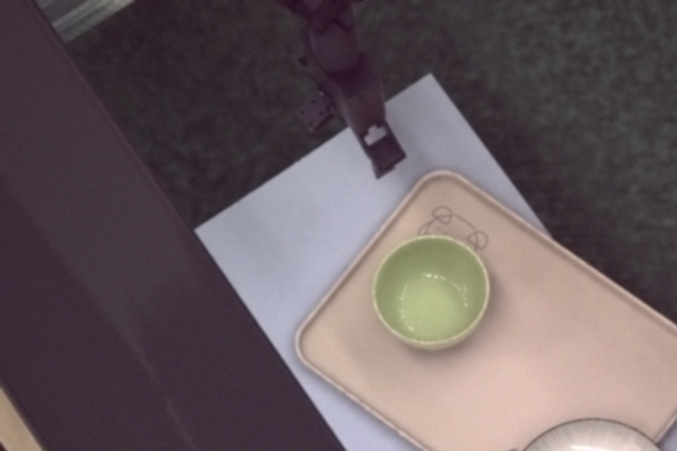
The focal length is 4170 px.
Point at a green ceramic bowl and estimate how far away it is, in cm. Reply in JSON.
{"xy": [453, 286], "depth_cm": 439.4}
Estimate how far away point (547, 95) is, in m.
5.140
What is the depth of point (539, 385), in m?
4.363
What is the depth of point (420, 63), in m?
5.161
